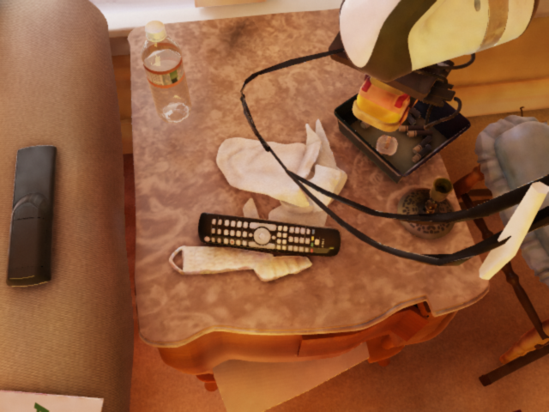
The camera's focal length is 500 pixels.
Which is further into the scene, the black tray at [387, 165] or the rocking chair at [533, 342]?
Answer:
rocking chair
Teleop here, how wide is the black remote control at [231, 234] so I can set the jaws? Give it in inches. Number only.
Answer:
1.9
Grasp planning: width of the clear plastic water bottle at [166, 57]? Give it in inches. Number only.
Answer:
2.4
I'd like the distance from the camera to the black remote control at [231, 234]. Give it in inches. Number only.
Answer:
29.6
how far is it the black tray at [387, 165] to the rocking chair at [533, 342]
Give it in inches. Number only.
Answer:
23.7
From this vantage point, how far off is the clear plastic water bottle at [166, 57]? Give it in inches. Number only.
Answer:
29.8
